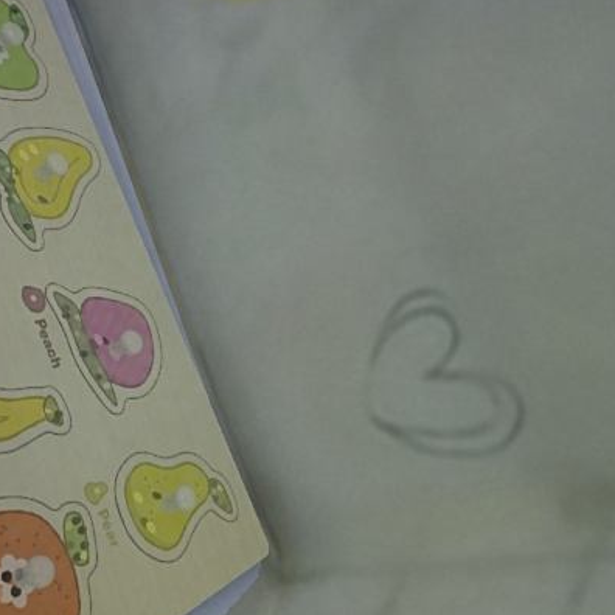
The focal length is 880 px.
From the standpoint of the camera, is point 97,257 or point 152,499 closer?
point 152,499

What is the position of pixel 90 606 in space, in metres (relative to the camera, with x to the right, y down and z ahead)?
(-0.081, 0.111, 0.334)

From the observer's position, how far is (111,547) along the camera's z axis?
349 mm

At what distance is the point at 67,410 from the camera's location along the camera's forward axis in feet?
1.17

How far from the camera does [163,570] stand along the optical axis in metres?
0.36

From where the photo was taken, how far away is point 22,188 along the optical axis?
0.38 metres

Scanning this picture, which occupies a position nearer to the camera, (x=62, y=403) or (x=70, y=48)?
(x=62, y=403)

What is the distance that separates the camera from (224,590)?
0.40m

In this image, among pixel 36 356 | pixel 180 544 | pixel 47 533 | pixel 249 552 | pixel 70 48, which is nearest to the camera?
pixel 47 533

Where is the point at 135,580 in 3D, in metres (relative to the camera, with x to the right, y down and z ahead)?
(-0.068, 0.108, 0.353)

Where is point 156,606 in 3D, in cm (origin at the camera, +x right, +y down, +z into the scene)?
(-6.0, 11.9, 35.6)

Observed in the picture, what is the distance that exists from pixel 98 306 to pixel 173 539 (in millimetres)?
105

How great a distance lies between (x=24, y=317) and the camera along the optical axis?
356 mm

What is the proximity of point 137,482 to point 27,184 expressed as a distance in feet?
0.45

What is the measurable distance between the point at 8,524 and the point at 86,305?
10.2cm

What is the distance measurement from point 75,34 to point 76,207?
10.8cm

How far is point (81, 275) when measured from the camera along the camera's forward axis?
1.270 ft

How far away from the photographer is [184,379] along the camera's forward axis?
1.356ft

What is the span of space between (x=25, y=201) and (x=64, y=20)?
0.12m

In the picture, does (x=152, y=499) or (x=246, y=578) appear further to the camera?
(x=246, y=578)

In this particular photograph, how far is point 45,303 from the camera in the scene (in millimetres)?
367

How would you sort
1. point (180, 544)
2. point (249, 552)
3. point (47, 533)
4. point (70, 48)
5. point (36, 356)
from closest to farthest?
point (47, 533), point (36, 356), point (180, 544), point (249, 552), point (70, 48)

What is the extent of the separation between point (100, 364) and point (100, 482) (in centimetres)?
5.1
